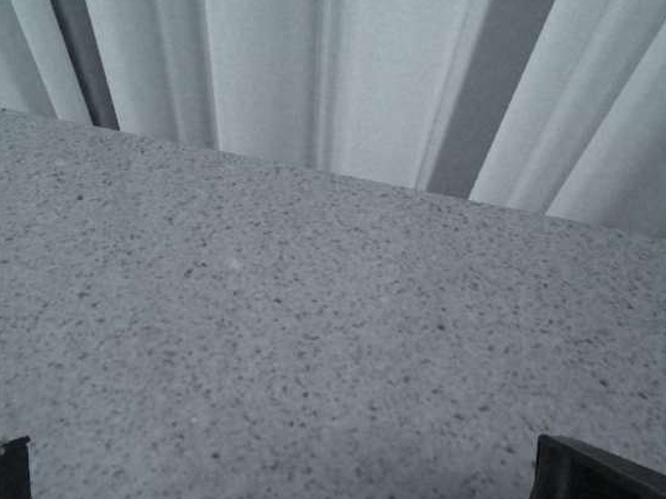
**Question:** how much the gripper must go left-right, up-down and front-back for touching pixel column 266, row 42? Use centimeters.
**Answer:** 1.6 cm left, 16.2 cm up, 24.2 cm forward

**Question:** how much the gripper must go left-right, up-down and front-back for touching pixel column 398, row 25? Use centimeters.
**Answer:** 6.2 cm right, 15.9 cm up, 20.4 cm forward

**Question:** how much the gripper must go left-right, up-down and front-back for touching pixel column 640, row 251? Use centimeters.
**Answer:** 21.2 cm right, 2.9 cm up, 20.4 cm forward

